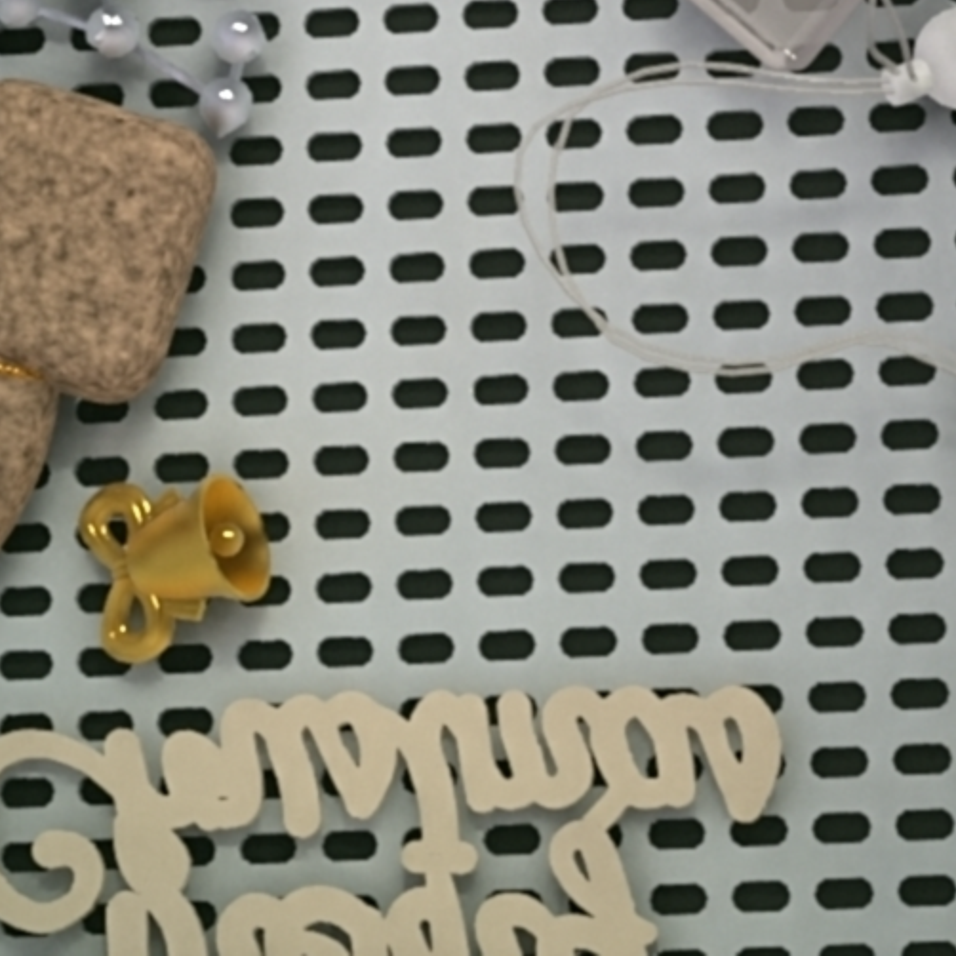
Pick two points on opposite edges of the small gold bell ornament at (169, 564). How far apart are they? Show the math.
Real size ≈ 2.6 cm
Endpoints: (112, 575), (268, 545)
Size in pixels = √((268 − 112)² + (575 − 545)²) = 159 px
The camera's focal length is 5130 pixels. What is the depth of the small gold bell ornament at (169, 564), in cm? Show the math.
Distance = focal length × real size ÷ size in pixels = 5130 × 2.6 ÷ 159 = 83.9 cm
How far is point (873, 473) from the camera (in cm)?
83.3
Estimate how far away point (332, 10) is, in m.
0.860
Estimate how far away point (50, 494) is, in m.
0.850
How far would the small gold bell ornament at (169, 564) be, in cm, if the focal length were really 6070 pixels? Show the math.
Distance = focal length × real size ÷ size in pixels = 6070 × 2.6 ÷ 159 = 99.3 cm
